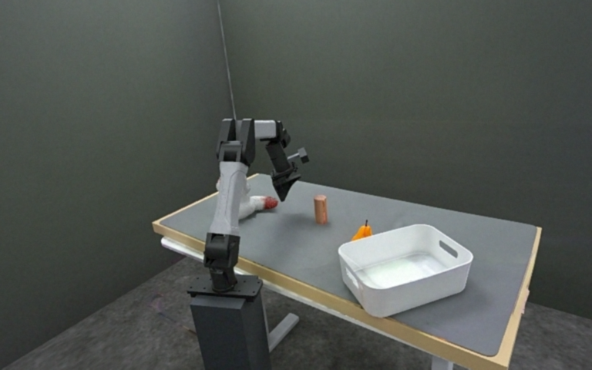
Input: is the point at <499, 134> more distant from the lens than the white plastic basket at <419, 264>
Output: Yes
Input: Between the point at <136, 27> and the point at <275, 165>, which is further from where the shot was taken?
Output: point at <136, 27>
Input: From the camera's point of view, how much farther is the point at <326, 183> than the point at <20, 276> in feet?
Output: 2.1
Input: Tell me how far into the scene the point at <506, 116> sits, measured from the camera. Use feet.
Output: 5.5
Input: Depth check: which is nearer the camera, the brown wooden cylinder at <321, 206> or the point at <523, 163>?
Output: brown wooden cylinder at <321, 206>
